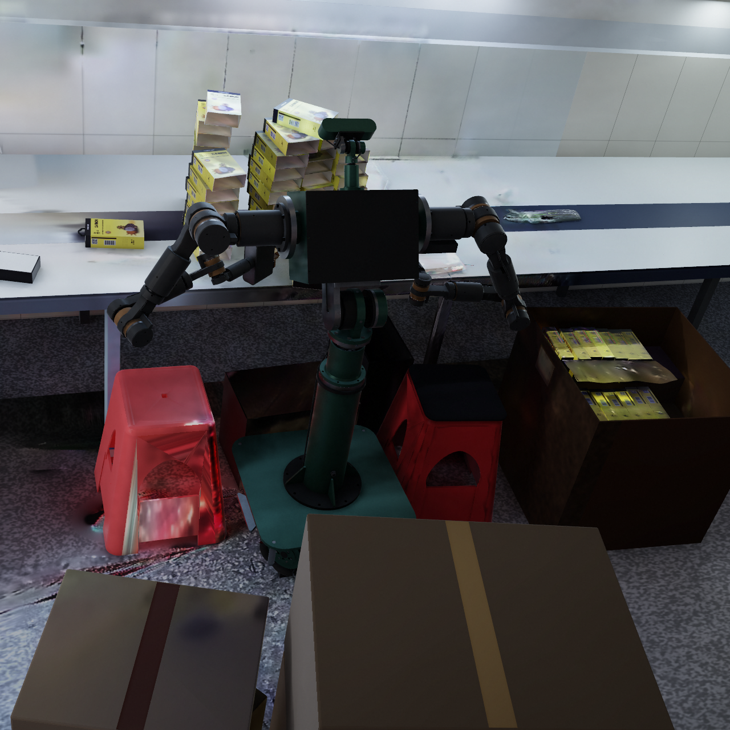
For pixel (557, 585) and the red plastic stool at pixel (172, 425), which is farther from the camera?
red plastic stool at pixel (172, 425)
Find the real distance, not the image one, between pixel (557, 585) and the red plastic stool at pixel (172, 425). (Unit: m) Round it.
1.4
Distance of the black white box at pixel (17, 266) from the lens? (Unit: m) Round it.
2.8
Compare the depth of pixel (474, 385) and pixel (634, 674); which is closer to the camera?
pixel (634, 674)
